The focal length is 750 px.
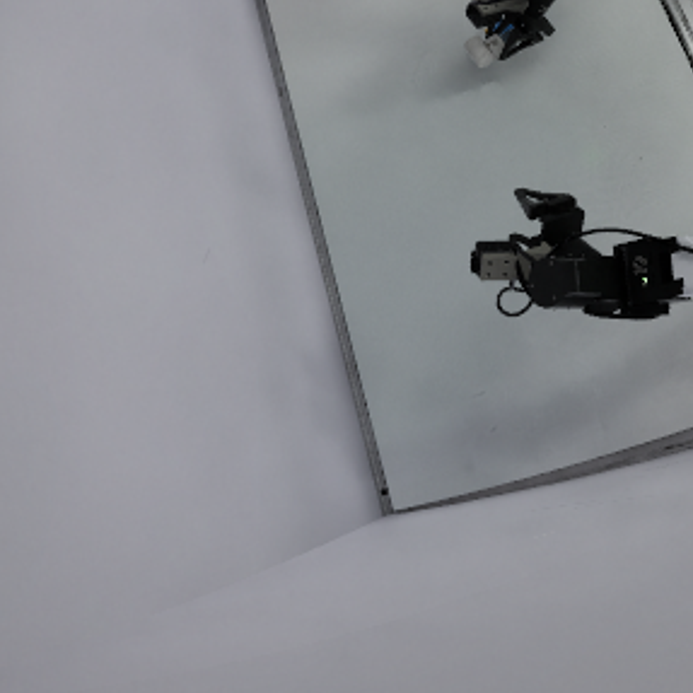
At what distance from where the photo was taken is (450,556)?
2.457 ft

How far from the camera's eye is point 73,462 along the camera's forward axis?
0.657 meters

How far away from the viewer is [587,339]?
1.158m

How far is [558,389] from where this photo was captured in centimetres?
117.4

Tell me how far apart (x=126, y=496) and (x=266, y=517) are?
26.5 centimetres

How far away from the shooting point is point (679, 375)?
1.100 metres

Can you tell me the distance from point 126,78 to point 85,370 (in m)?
0.425

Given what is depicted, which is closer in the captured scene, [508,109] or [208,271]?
[208,271]

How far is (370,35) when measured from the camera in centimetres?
131.7

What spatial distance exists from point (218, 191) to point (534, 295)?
0.498 meters

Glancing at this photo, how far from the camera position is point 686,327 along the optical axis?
3.599ft

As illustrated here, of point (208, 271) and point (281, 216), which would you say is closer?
point (208, 271)

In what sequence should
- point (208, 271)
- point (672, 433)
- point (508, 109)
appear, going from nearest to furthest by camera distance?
point (208, 271) < point (672, 433) < point (508, 109)

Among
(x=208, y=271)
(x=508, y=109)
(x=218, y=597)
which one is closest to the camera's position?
(x=218, y=597)

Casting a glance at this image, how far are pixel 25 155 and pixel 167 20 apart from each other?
0.478 meters

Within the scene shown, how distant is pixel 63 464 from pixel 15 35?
1.511 ft

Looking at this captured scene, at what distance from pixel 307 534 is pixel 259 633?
47.1 cm

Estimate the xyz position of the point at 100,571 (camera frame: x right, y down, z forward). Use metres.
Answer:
(-0.222, 0.211, 0.647)

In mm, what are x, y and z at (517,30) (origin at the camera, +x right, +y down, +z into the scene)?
(273, -487, 1078)

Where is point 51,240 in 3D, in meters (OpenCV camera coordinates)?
(-0.295, -0.100, 0.705)

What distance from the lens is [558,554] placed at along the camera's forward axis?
2.049 feet

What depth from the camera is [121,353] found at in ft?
2.517
